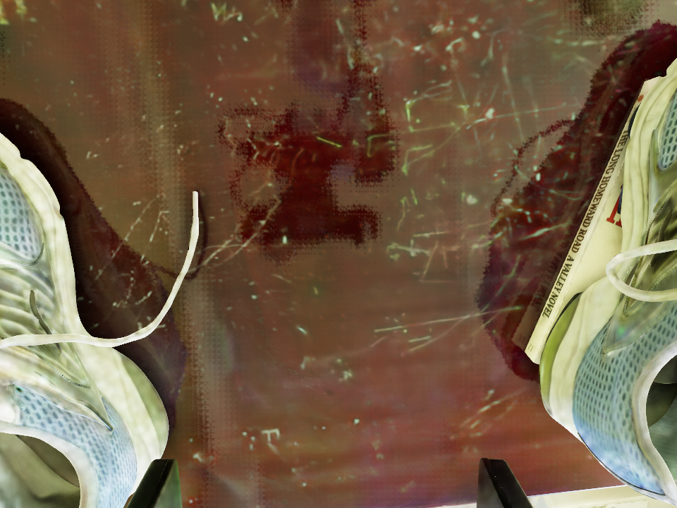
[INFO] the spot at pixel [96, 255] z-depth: 0.292 metres
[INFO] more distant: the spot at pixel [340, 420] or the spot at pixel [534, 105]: The spot at pixel [340, 420]
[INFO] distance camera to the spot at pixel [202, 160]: 0.282 metres
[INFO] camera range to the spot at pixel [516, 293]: 0.316 metres
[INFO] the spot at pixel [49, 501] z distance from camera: 0.273 metres
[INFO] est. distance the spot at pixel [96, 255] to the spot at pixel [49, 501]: 0.146 metres
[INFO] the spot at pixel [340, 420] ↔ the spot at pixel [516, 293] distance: 0.147 metres
